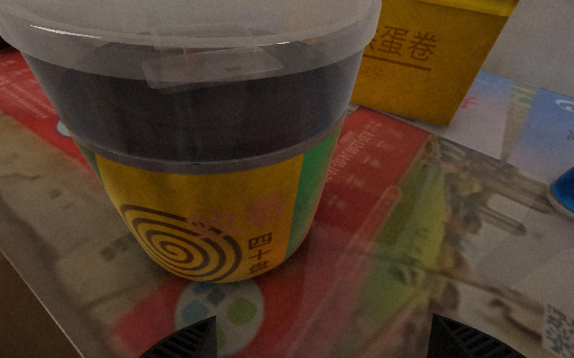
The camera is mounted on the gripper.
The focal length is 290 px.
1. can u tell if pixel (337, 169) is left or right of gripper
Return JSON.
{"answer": "right"}
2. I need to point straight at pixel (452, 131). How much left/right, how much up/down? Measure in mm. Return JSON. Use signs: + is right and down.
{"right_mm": 153, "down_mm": -65}
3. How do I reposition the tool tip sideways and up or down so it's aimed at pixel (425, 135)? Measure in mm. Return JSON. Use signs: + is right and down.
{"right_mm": 122, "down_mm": -61}
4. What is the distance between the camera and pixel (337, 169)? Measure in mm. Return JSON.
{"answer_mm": 239}
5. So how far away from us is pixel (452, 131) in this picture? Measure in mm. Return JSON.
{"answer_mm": 292}
